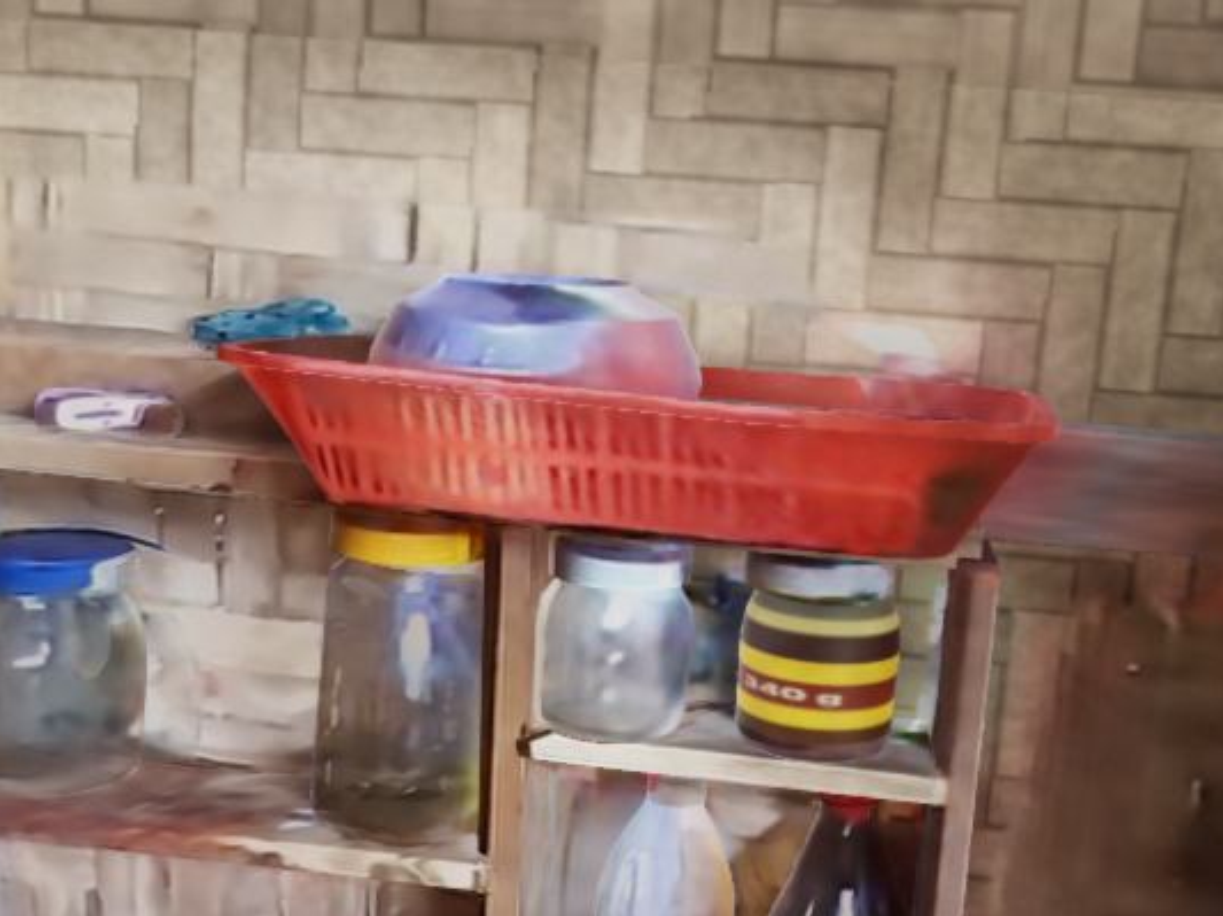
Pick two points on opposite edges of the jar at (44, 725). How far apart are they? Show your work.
True size ≈ 9.5 cm
Edges: (44, 601), (44, 796)
Size in pixels = 796 - 601 = 195 px
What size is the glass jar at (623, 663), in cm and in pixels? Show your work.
True size ≈ 7.0 cm
Edges: (534, 658), (690, 667)
Size in pixels = √((690 - 534)² + (667 - 658)²) = 156 px
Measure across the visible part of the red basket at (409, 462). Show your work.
True size ≈ 28.9 cm
Edges: (275, 417), (1011, 478)
Size in pixels = √((1011 - 275)² + (478 - 417)²) = 739 px
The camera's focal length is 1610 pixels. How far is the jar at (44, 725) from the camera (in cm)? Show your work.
Distance from the camera = focal length · true size / size in pixels = 1610 · 9.5 / 195 = 78.4 cm
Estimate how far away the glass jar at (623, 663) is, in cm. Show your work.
Distance from the camera = focal length · true size / size in pixels = 1610 · 7.0 / 156 = 72.2 cm
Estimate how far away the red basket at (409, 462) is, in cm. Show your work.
Distance from the camera = focal length · true size / size in pixels = 1610 · 28.9 / 739 = 63.0 cm
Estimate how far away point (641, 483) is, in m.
0.623
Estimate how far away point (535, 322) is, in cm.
62.0
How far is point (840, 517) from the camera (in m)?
0.617
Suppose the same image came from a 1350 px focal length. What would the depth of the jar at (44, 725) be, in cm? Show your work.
Distance from the camera = focal length · true size / size in pixels = 1350 · 9.5 / 195 = 65.8 cm
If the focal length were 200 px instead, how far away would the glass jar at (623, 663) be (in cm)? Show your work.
Distance from the camera = focal length · true size / size in pixels = 200 · 7.0 / 156 = 9.0 cm
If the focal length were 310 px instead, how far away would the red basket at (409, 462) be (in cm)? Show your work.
Distance from the camera = focal length · true size / size in pixels = 310 · 28.9 / 739 = 12.1 cm
